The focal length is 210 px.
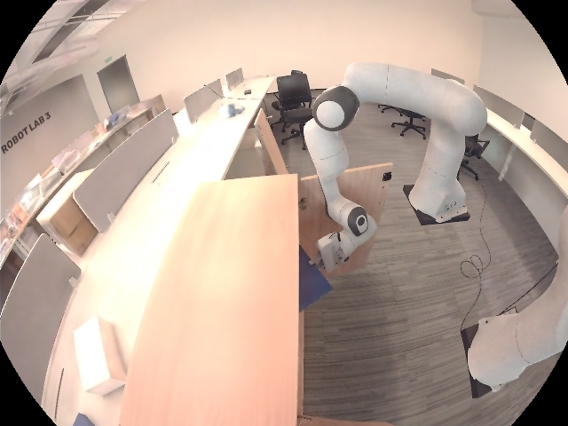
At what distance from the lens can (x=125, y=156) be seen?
1.097 m

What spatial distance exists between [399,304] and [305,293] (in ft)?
3.031

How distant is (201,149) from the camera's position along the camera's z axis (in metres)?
1.463

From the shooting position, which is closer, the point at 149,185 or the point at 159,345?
the point at 159,345

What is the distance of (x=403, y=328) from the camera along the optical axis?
1.065 m

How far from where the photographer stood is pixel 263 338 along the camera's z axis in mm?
394

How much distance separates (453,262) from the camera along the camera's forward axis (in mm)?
1306

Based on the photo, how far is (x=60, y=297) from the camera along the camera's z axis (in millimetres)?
553

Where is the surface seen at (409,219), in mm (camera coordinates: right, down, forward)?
(1121, 59, 1691)

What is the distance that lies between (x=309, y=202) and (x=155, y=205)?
0.825 meters

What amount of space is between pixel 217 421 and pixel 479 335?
1.850 feet

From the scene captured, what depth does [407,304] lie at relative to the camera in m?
1.173

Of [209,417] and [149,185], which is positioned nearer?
[209,417]

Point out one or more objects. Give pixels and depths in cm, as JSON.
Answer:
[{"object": "white box", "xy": [94, 338], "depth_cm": 42.6}, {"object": "cloth", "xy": [231, 110], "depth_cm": 188.8}, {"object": "wooden panel", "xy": [264, 127], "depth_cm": 176.5}]

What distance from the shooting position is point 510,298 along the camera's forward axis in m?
0.921

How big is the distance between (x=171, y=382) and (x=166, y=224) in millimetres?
744

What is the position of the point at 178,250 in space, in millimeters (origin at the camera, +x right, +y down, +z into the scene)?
(-321, 115, 594)

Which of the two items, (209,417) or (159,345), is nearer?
(209,417)
